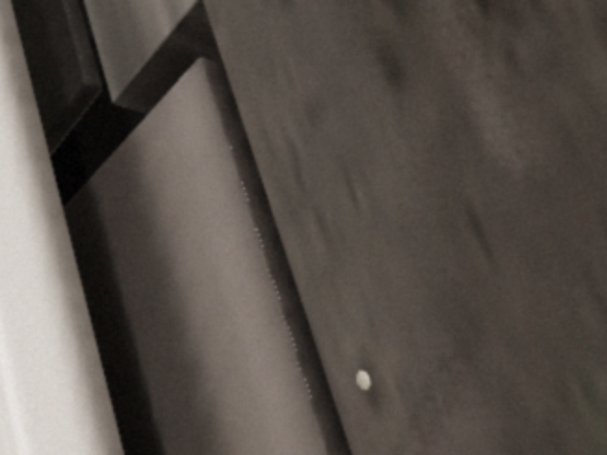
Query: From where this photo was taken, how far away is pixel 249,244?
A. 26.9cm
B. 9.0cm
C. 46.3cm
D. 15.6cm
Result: B
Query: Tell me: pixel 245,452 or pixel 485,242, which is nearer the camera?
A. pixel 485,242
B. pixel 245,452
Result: A
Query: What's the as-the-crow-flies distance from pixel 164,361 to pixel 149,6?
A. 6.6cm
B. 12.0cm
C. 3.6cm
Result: A
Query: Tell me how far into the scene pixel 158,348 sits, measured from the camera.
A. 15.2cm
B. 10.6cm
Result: B
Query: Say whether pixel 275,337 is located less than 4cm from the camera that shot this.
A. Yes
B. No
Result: B
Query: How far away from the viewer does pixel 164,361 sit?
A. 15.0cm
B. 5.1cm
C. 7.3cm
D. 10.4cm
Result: D
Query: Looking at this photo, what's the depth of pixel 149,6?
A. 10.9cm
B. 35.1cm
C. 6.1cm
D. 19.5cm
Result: A
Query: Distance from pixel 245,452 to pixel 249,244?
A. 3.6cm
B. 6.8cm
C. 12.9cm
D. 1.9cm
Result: A
